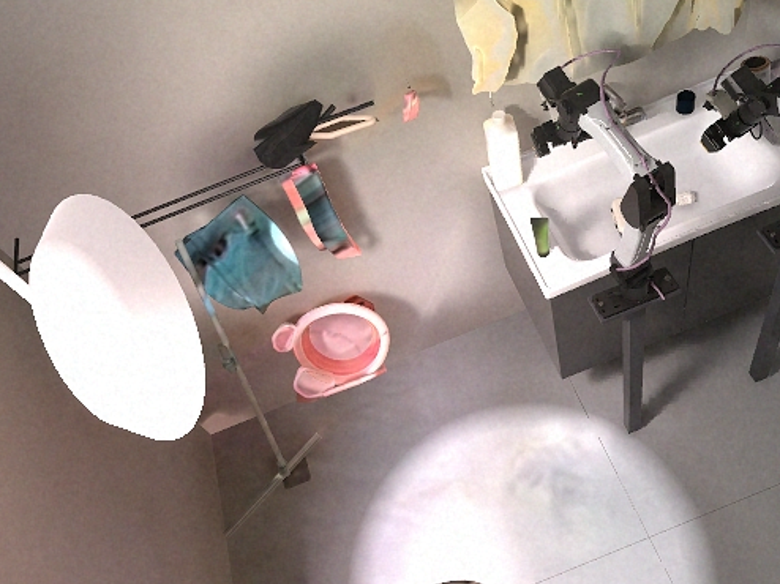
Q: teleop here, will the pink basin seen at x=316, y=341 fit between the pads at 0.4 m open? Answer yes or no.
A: yes
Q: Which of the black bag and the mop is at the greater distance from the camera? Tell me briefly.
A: I think the mop.
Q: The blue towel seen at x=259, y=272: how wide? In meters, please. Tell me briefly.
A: I'd estimate 0.26 m.
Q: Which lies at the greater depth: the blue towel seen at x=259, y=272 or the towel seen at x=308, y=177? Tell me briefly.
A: The blue towel sits farther back.
